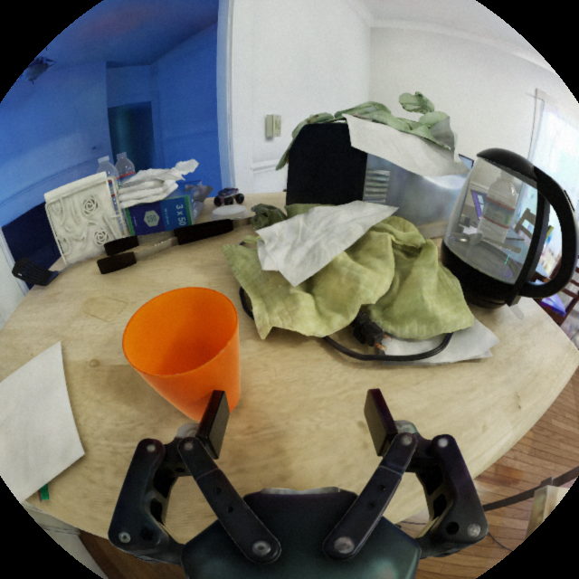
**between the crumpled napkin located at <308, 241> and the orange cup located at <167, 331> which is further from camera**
The crumpled napkin

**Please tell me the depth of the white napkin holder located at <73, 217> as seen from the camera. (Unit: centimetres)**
32.7 centimetres

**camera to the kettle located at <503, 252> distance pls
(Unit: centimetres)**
20.8 centimetres

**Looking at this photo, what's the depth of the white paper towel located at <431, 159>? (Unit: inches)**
9.7 inches

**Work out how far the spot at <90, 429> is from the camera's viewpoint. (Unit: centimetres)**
13.2 centimetres

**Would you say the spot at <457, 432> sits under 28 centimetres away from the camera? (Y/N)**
Y

